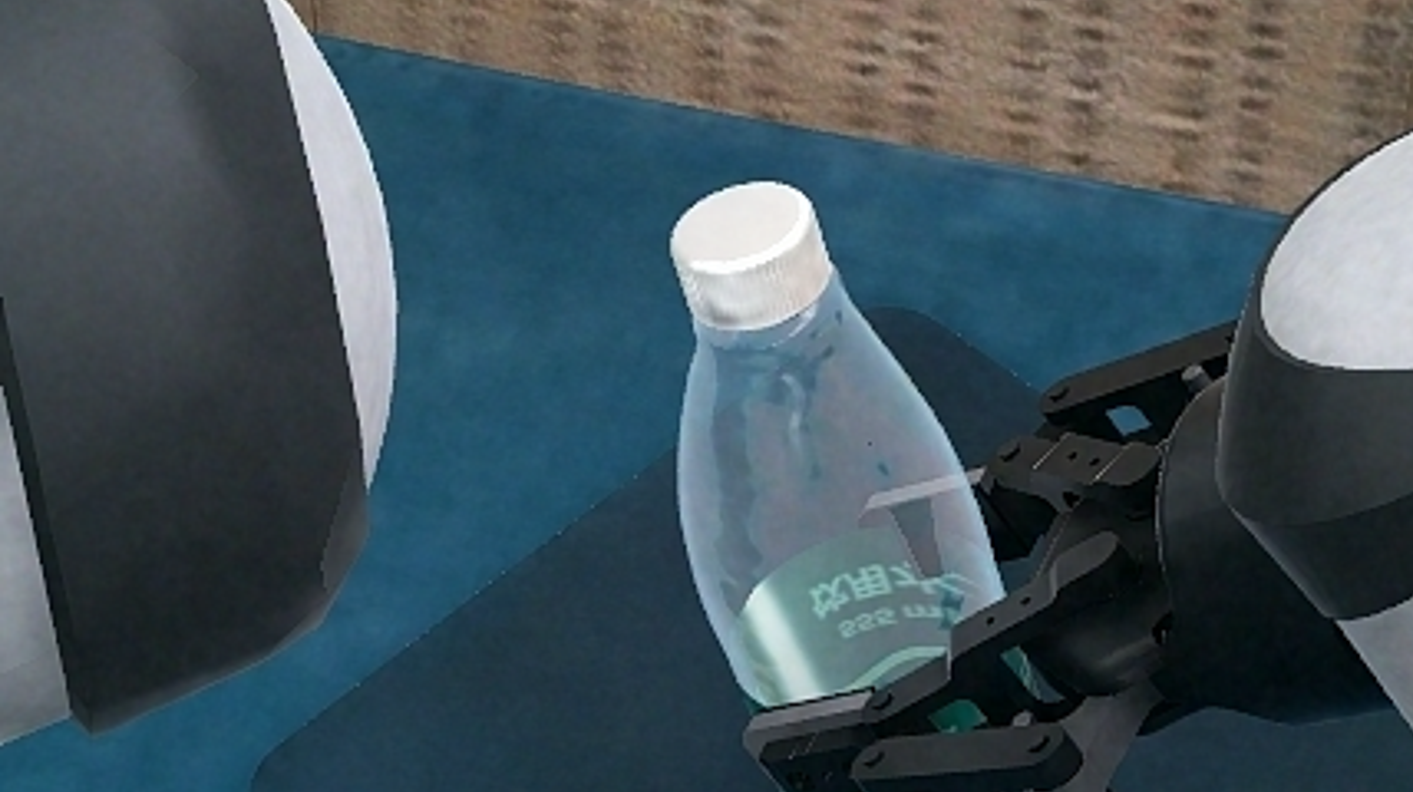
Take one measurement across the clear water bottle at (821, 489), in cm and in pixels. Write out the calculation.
Physical span ≈ 6.0 cm
Opposite edges: (687, 541), (947, 442)
Apparent span = √((947 − 687)² + (541 − 442)²) = 278 px
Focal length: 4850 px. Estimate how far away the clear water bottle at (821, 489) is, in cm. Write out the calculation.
Depth = focal length × physical span / apparent span = 4850 × 6.0 / 278 = 104.7 cm
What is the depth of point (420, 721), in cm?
126.0
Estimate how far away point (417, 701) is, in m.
1.264
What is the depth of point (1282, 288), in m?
0.806
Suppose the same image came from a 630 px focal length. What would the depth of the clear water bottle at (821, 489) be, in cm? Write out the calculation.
Depth = focal length × physical span / apparent span = 630 × 6.0 / 278 = 13.6 cm
